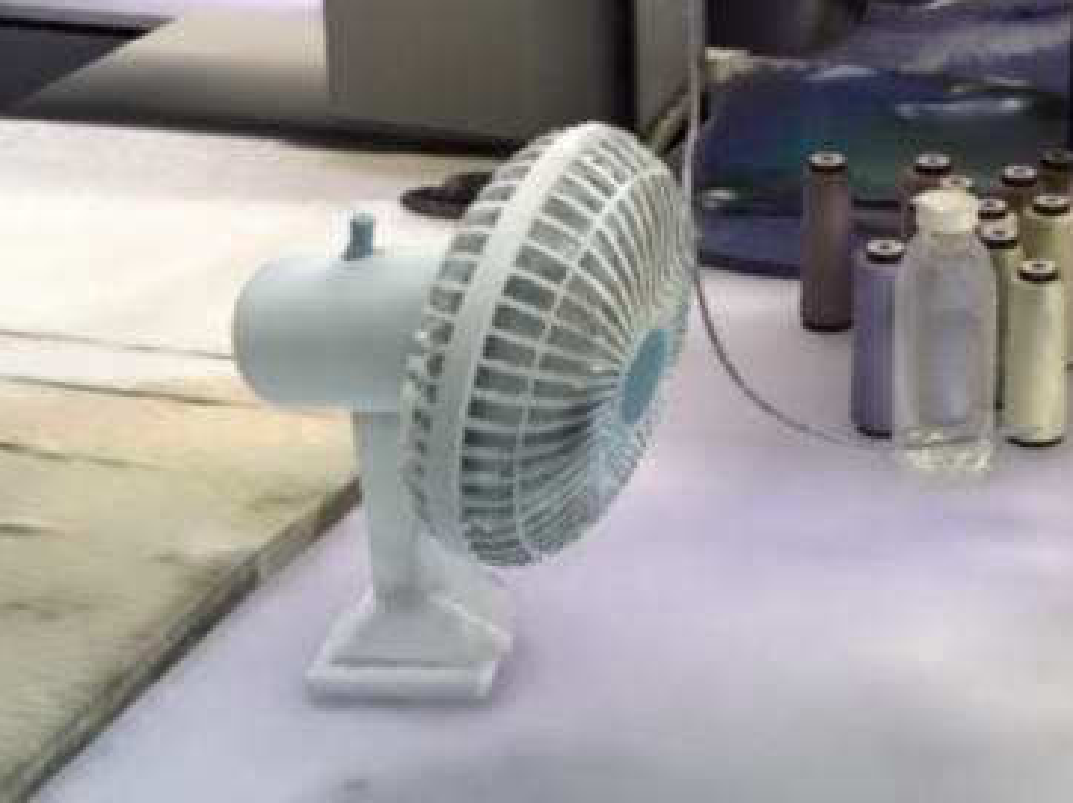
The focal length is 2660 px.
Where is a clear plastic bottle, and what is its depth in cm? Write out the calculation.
Location: (964, 288)
Endpoints: (895, 336), (995, 336)
Span in the image = 995 − 895 = 100 px
True span ≈ 6.3 cm
Depth = focal length × true span ÷ span in the image = 2660 × 6.3 ÷ 100 = 167.6 cm
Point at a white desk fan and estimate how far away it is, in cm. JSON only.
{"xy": [564, 280], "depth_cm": 128.2}
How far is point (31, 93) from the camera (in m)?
2.546
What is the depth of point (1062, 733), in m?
1.400
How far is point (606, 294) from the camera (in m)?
1.301
